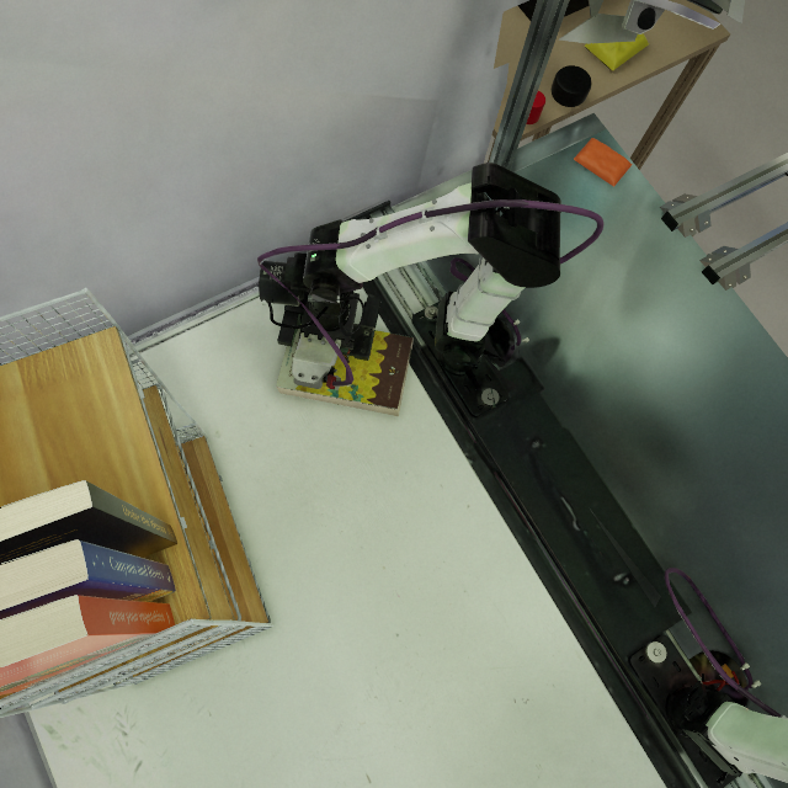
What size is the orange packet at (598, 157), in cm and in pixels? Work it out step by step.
Physical size: about 8.9 cm
Endpoints: (582, 147), (623, 174)
Size in the image = sqrt((623 - 582)^2 + (174 - 147)^2) = 49 px
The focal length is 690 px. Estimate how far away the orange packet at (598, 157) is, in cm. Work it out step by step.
Depth = focal length * physical size / size in the image = 690 * 8.9 / 49 = 125.3 cm
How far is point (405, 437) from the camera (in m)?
1.08
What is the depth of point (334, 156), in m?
1.03
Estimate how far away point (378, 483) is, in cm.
105.7
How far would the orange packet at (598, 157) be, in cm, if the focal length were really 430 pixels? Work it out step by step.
Depth = focal length * physical size / size in the image = 430 * 8.9 / 49 = 78.1 cm
